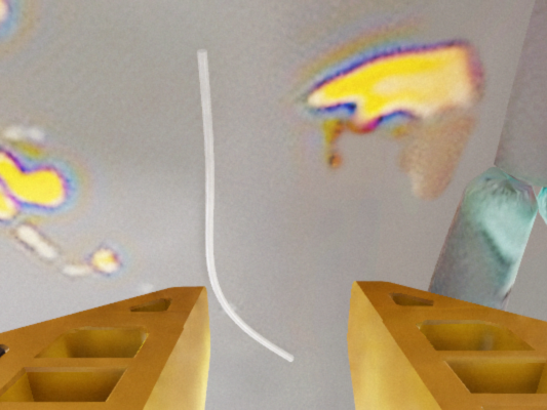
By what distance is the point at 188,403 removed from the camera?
85 mm

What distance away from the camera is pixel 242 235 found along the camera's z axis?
13.3cm

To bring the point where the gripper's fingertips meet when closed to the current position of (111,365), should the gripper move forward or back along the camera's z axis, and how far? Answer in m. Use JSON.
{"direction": "back", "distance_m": 0.037}

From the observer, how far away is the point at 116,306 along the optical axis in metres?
0.09

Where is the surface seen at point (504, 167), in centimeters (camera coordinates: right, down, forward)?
(4.1, -0.7, 11.3)

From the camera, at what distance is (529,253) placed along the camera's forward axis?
140 millimetres

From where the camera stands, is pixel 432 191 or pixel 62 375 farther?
pixel 432 191

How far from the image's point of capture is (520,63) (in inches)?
4.12

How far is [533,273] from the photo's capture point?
0.14 m

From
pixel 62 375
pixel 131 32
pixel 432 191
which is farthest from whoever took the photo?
pixel 432 191

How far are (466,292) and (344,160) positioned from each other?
1.38 inches

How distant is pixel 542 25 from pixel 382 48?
2.5 cm

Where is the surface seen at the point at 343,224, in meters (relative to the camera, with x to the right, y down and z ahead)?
(0.014, 0.004, 0.132)

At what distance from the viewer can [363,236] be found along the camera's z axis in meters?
0.13

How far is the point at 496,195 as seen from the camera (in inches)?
4.49

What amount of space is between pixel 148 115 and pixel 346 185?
0.04 meters

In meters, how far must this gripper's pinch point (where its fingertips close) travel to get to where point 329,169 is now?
0.03

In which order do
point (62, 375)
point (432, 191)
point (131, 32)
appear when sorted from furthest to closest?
point (432, 191)
point (131, 32)
point (62, 375)

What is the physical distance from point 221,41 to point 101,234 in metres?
0.05

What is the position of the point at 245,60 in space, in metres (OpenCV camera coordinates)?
(-0.005, -0.025, 0.109)

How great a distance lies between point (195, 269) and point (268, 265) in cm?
1.6

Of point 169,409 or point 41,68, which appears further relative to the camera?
point 41,68

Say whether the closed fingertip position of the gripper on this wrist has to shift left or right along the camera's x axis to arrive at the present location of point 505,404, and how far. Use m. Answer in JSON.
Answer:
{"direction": "right", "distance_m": 0.020}

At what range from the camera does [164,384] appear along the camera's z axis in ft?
0.23

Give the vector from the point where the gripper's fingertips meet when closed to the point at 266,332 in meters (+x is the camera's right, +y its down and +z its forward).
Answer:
(-0.003, 0.011, 0.045)

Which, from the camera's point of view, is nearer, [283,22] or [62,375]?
[62,375]
